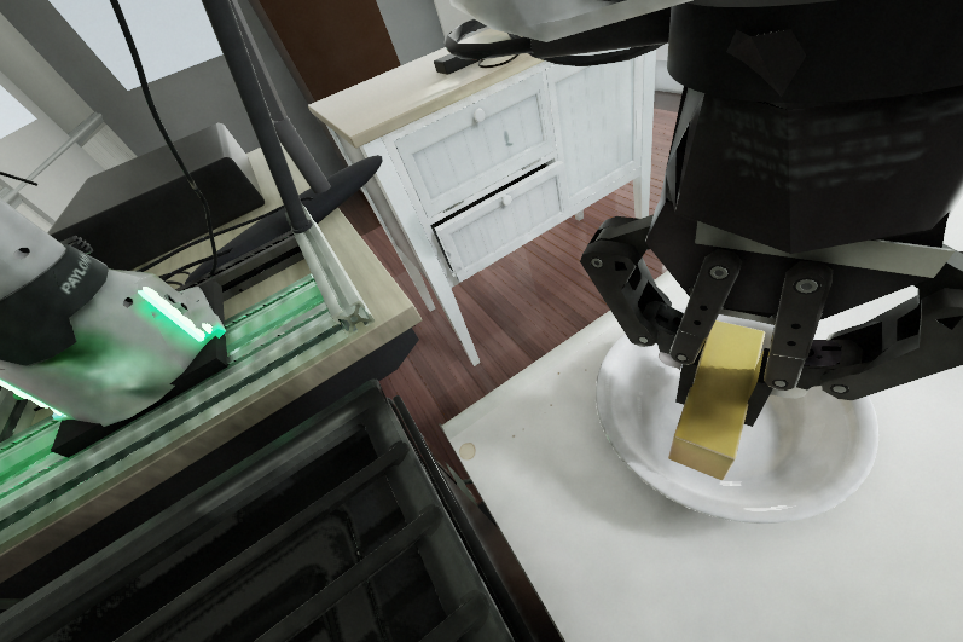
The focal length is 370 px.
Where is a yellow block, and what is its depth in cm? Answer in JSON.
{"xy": [713, 437], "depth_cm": 17.5}
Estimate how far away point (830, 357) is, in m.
0.150
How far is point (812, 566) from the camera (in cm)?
18.1
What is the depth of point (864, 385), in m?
0.139
